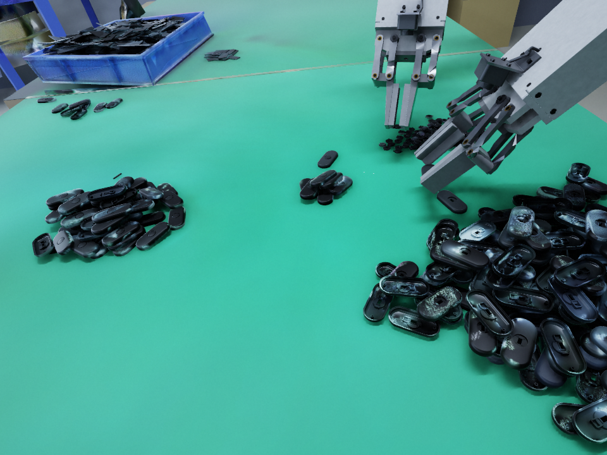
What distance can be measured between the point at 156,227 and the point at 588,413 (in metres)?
0.451

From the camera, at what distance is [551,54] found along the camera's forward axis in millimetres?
290

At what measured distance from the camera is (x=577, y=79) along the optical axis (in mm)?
278

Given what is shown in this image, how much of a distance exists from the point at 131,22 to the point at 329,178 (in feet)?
3.046

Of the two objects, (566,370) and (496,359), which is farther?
(496,359)

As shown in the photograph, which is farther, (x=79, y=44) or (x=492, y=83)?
(x=79, y=44)

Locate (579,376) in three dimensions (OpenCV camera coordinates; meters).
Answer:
(0.211, 0.114, 0.254)

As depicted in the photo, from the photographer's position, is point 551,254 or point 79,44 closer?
point 551,254

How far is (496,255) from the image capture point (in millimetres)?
316

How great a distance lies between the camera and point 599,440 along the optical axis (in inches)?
8.60

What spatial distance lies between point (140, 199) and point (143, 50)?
24.11 inches

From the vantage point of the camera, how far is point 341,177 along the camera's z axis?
0.467 m

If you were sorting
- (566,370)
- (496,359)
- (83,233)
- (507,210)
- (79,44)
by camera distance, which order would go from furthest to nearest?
(79,44) → (83,233) → (507,210) → (496,359) → (566,370)

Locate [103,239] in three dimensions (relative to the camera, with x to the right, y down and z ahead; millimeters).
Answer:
(-232, 15, 424)

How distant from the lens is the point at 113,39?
2.833ft

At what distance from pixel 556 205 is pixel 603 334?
0.510ft

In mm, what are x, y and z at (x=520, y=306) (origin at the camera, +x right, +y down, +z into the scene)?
(177, 64, 274)

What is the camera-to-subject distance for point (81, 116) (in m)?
0.767

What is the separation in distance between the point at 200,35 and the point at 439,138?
98.8cm

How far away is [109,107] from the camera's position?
2.575ft

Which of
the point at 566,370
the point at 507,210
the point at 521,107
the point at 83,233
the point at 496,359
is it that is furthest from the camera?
the point at 83,233

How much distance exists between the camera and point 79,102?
0.803 m
